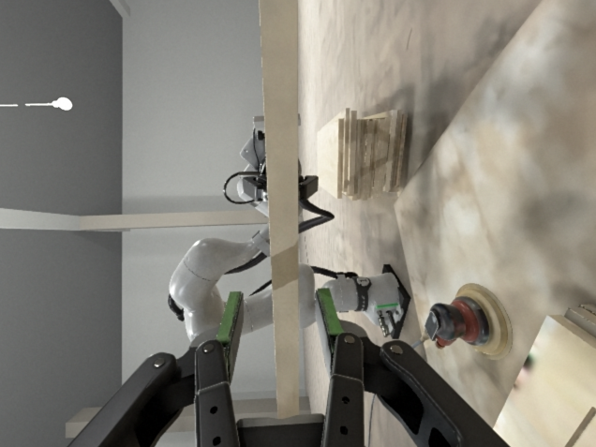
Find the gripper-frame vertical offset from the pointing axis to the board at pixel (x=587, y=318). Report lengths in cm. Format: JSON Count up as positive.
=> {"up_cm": -9.8}
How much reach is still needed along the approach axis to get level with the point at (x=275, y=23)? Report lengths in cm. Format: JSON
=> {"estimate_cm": 1.6}
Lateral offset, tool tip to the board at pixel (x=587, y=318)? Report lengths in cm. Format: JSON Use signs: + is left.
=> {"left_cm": -35.5}
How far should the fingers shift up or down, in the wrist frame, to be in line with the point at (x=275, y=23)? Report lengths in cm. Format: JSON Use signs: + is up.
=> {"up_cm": 15.2}
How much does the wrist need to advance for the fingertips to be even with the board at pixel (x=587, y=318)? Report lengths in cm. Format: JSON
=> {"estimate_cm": 8.3}
